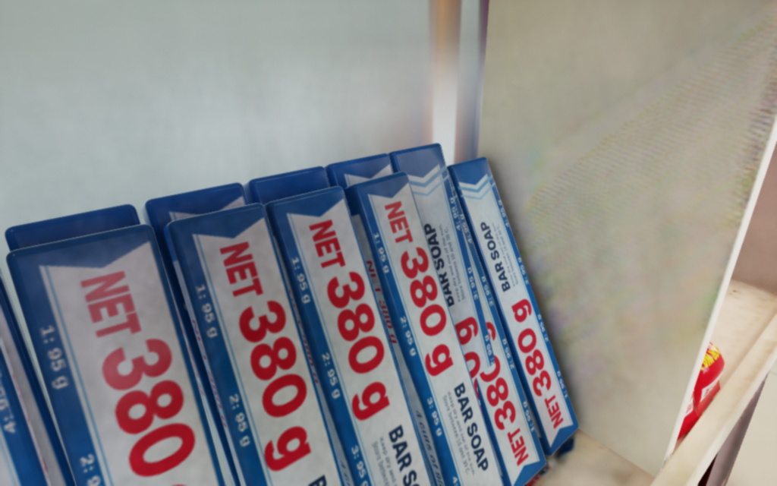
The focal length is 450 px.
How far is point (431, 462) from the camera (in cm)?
36.9
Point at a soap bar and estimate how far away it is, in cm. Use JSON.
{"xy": [276, 411], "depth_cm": 28.5}
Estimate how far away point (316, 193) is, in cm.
32.0
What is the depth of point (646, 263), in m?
0.401
